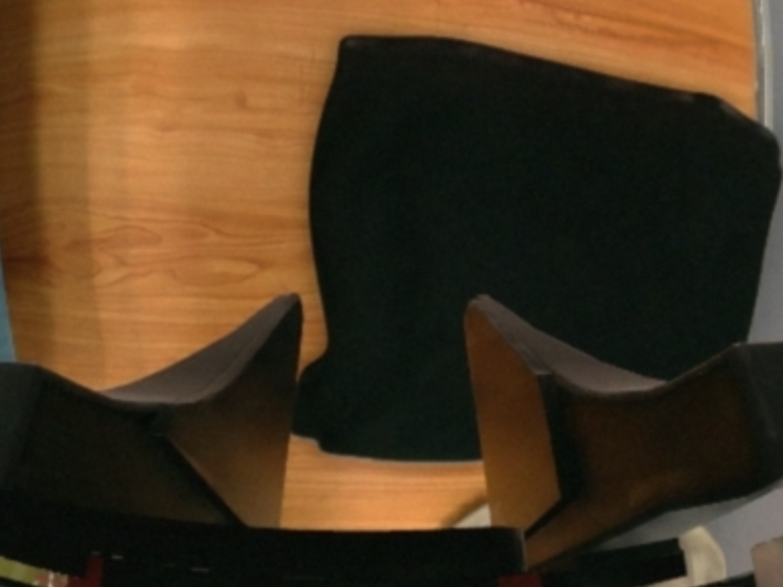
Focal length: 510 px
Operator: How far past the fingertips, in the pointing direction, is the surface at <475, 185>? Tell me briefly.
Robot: 3.8 inches more.
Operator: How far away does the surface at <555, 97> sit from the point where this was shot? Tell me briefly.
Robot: Estimated at 9.2 inches.
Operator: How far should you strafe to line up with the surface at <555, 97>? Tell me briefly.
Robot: For the surface at <555, 97>: 3.5 inches to the right.
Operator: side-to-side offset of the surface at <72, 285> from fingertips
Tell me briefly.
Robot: Estimate: 6.3 inches to the left.
